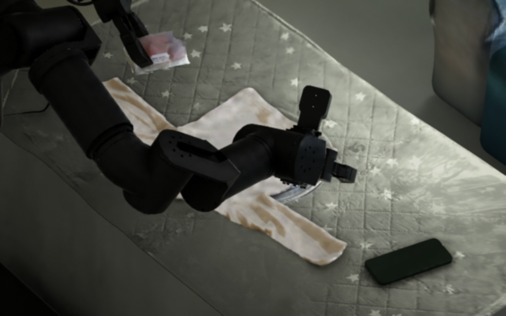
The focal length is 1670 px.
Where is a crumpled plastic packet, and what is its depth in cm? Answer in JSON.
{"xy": [162, 52], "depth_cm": 339.1}
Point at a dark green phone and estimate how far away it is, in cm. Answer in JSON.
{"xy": [416, 261], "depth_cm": 307.0}
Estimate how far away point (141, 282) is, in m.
3.17
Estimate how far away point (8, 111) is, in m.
3.39
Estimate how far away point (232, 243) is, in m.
3.11
